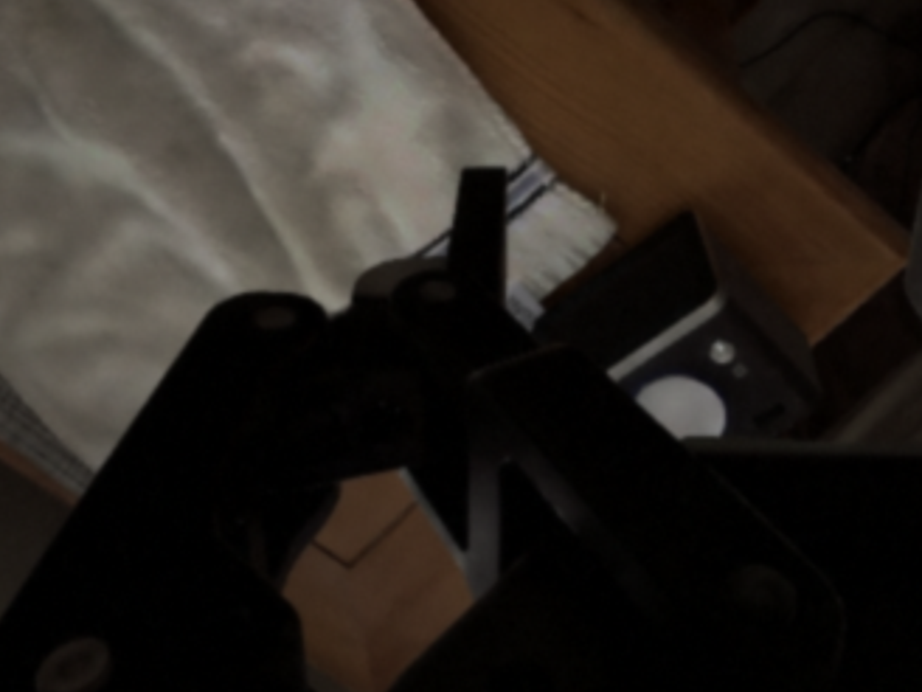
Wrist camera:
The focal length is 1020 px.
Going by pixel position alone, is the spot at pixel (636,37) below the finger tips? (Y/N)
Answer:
N.
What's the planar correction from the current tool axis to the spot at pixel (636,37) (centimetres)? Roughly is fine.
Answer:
The sideways and vertical offset from the gripper's axis to the spot at pixel (636,37) is 1 centimetre right and 5 centimetres down.
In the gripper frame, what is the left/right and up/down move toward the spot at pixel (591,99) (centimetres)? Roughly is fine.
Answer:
Go 1 centimetre to the left and 8 centimetres down.
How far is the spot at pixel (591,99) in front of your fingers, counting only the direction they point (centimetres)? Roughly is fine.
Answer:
That'd be 27 centimetres.
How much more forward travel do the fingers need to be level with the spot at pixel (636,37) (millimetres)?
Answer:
Looks like 266 millimetres.
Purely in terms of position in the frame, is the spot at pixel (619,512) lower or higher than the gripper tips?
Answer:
In the frame, the spot at pixel (619,512) appears lower than the gripper tips.
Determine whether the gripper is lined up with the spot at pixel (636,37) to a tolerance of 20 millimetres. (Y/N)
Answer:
N
